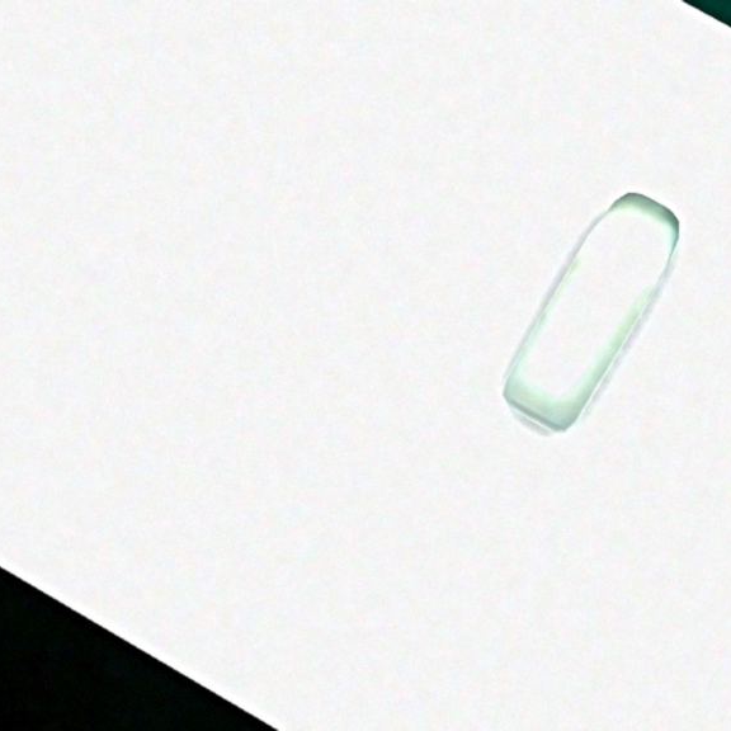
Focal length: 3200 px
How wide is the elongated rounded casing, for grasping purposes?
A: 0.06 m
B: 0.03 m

B

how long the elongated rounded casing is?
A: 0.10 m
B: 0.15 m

A

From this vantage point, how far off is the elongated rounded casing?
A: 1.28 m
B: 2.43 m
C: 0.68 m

A

